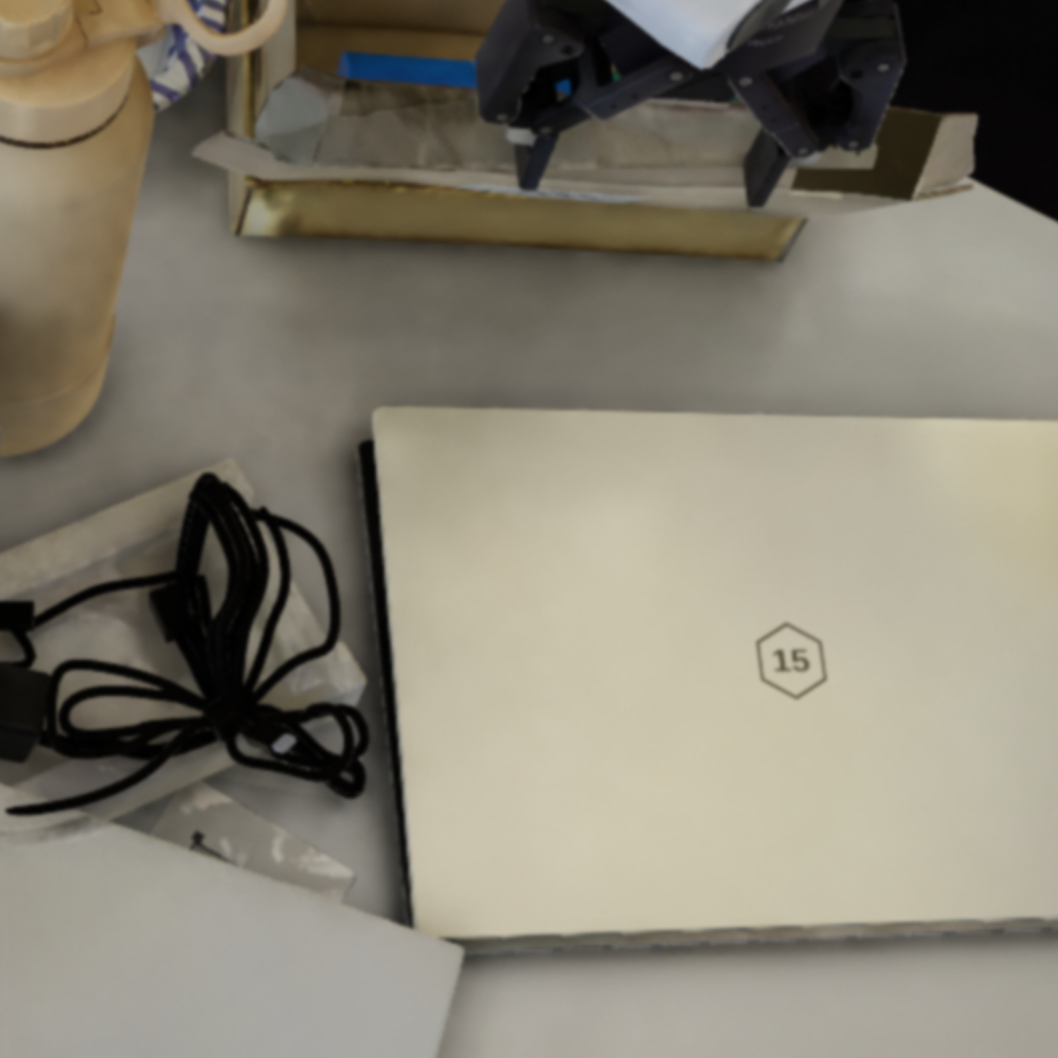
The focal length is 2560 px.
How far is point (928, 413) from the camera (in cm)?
118.3
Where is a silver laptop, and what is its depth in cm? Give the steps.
Location: (988, 688)
Edges: (768, 414), (790, 941)
Span in pixels = sqrt((790 - 768)^2 + (941 - 414)^2) = 527 px
Actual span ≈ 22.9 cm
Depth = focal length * actual span / span in pixels = 2560 * 22.9 / 527 = 111.2 cm
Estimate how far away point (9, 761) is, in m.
0.981
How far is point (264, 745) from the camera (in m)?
0.944
